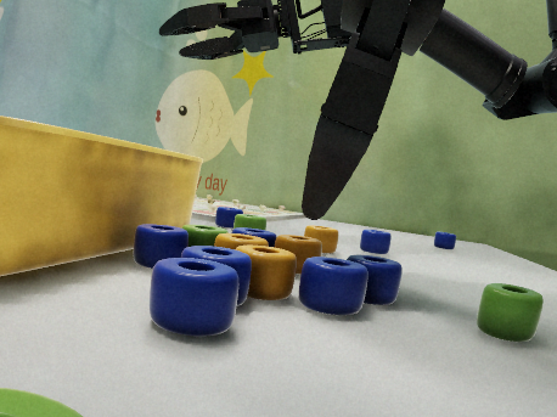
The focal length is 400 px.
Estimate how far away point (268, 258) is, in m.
0.16
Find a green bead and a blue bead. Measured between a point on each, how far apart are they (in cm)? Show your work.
Green bead: pixel (516, 306), depth ≈ 12.7 cm
Blue bead: pixel (181, 281), depth ≈ 11.1 cm
Difference across the image ≈ 12.2 cm
Depth difference = 12.7 − 11.1 = 1.6 cm
Straight-line distance = √(difference across the image² + depth difference²) = √(12.2² + 1.6²) = 12.3 cm
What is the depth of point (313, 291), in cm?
15.3
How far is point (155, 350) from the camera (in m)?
0.10
